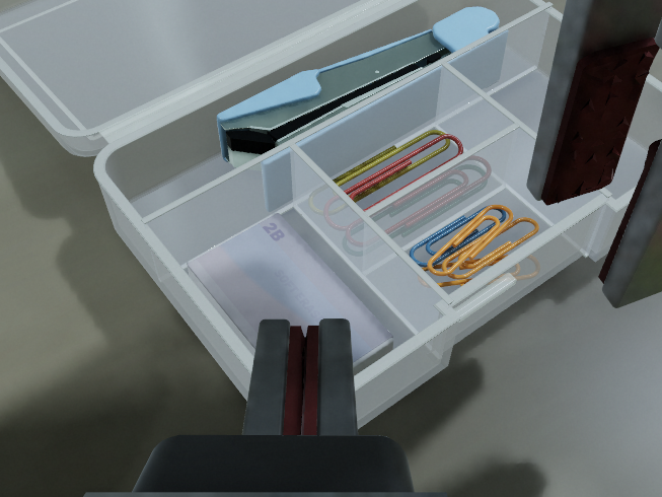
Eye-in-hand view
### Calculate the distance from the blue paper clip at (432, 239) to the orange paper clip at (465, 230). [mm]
approximately 9 millimetres

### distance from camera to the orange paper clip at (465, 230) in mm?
approximately 239 millimetres

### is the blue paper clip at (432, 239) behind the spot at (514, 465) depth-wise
yes

